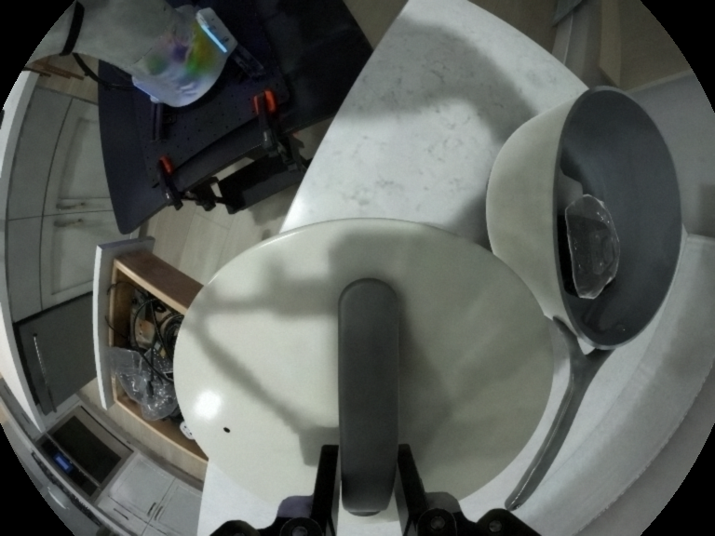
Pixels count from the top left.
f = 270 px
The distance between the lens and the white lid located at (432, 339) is 9.9 cm.
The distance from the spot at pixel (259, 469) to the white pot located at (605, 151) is 40.4 cm.
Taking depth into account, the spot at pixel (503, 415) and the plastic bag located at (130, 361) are 61.4 cm apart.
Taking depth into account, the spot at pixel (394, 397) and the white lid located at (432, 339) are 2.8 cm apart.
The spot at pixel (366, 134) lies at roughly 22.3 cm from the camera.
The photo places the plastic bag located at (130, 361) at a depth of 38.5 cm.
